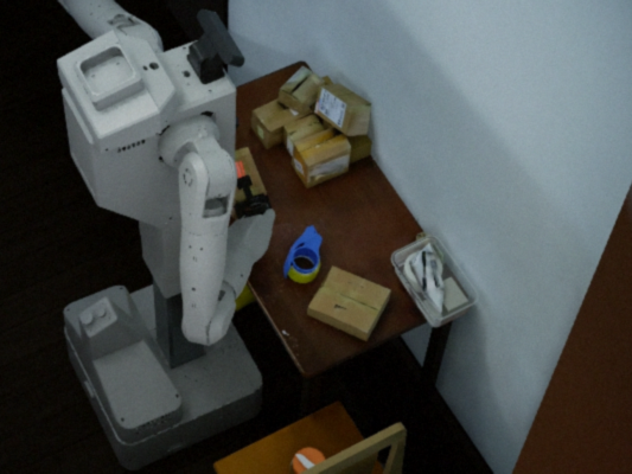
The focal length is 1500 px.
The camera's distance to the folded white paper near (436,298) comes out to 429 cm.
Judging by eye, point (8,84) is 564 cm from the camera.
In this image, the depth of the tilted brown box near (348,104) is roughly 445 cm.
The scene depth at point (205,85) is 366 cm.
